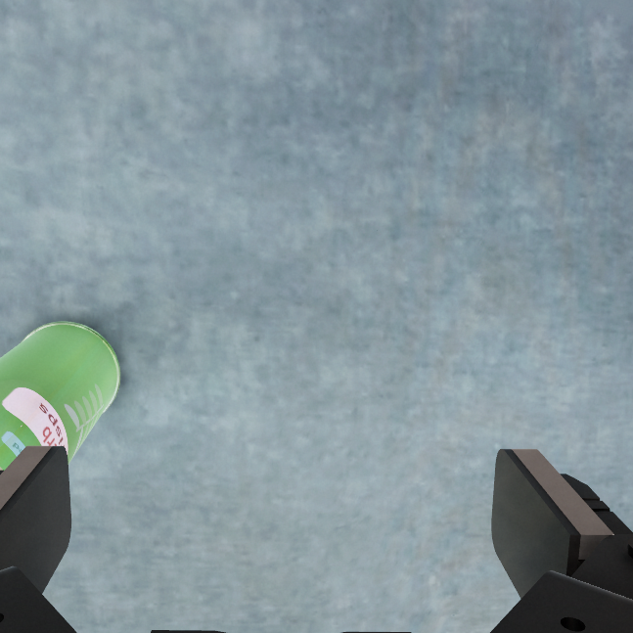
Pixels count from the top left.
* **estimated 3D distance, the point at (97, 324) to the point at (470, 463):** 25.3 cm
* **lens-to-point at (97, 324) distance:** 44.1 cm
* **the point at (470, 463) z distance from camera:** 47.6 cm
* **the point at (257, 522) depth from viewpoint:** 47.5 cm
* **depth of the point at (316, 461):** 46.9 cm
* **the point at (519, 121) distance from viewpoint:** 43.2 cm
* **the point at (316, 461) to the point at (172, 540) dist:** 10.9 cm
